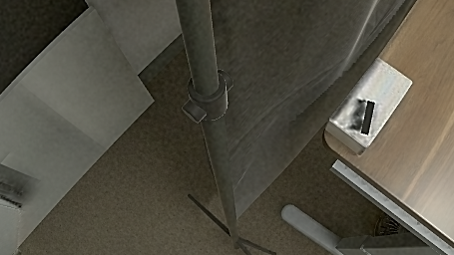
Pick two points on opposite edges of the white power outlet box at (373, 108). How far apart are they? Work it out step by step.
Physical size ≈ 7.0 cm
Endpoints: (350, 91), (387, 119)
Size in the image = √((387 - 350)² + (119 - 91)²) = 46 px
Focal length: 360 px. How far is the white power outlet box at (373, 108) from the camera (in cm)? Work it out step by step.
Depth = focal length × physical size / size in the image = 360 × 7.0 / 46 = 54.8 cm
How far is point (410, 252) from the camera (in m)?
0.612
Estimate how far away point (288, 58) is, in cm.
41.0
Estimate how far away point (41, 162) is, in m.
1.119
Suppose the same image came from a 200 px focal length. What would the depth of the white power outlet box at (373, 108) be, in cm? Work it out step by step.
Depth = focal length × physical size / size in the image = 200 × 7.0 / 46 = 30.4 cm
